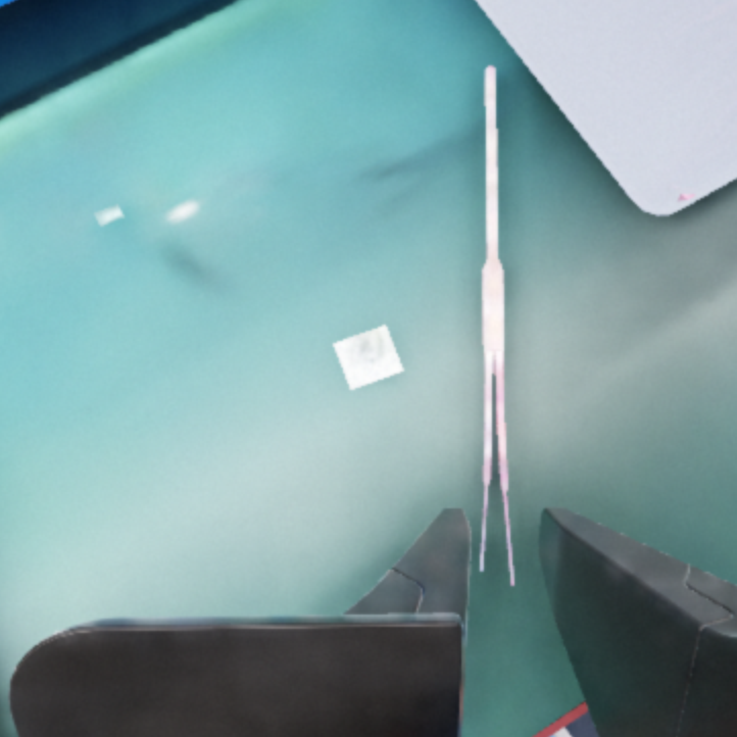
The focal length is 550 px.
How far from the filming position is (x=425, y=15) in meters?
0.151

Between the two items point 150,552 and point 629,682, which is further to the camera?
point 150,552

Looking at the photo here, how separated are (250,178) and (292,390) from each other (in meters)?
0.051

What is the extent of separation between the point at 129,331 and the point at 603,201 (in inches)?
4.57

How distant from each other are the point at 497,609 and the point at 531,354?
6.0 centimetres

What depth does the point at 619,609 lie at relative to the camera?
6.7 cm

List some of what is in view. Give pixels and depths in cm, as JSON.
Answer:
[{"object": "grey tray", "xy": [670, 64], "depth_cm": 9.6}, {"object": "scrap", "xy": [372, 366], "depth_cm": 12.9}]

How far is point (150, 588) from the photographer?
121 millimetres

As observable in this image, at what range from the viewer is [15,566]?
124 mm

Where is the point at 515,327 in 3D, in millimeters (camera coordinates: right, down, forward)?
(36, -8, 131)

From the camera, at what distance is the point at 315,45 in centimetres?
15.0

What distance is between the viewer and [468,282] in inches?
5.28

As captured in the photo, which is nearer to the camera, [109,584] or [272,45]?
[109,584]

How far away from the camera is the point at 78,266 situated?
0.140 meters

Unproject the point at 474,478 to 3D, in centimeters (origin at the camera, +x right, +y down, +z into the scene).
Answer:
(2.5, 2.6, 12.3)

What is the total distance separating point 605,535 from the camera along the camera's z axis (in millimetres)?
82

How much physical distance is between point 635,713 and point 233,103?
0.494 feet

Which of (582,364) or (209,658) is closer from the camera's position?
(209,658)
